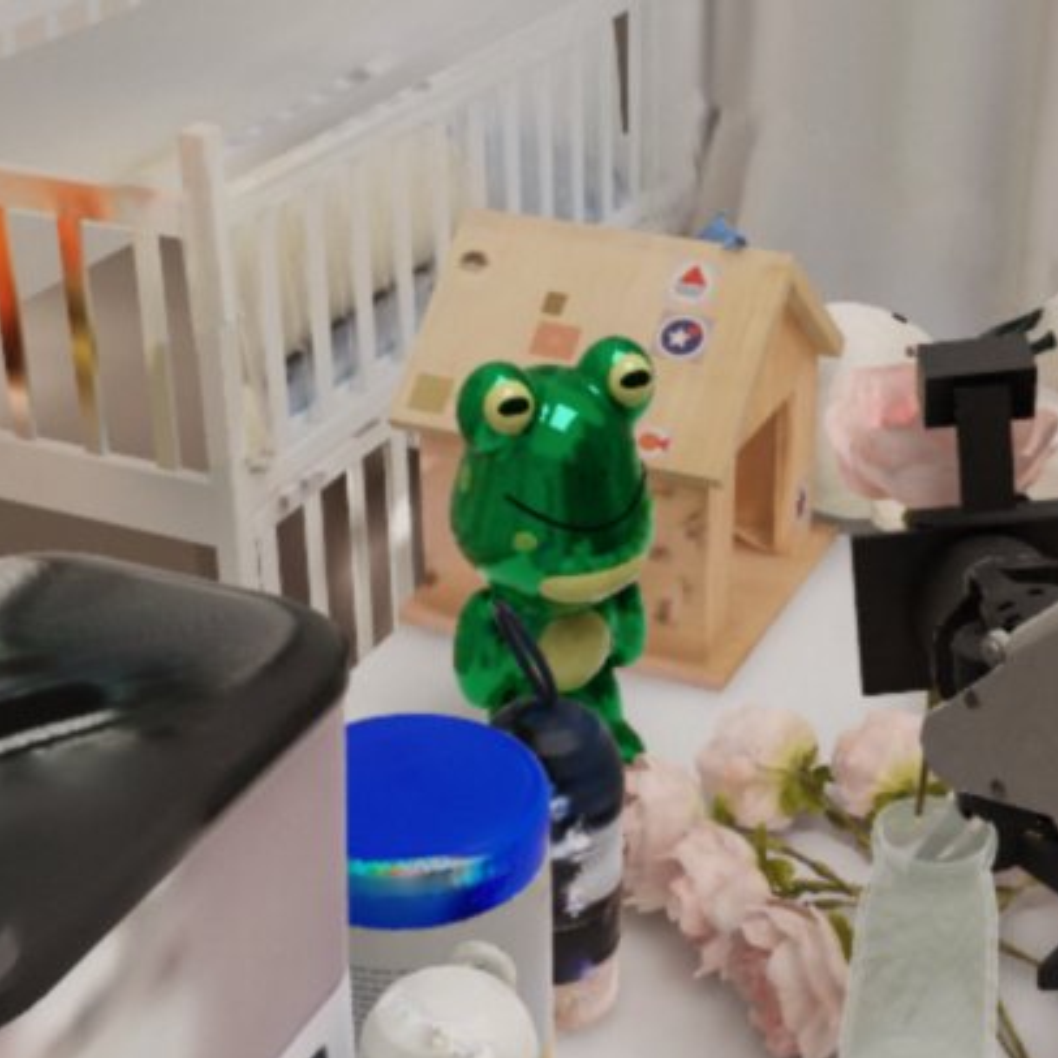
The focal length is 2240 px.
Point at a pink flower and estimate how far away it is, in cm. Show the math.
Position in the image: (796, 955)
Edge pixels: (775, 1055), (796, 904)
Apparent size = √((796 − 775)² + (1055 − 904)²) = 152 px
Physical size ≈ 7.6 cm
Depth = focal length × physical size / apparent size = 2240 × 7.6 / 152 = 112.0 cm
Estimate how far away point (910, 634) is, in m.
0.876
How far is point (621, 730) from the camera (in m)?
1.321
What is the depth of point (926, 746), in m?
0.744
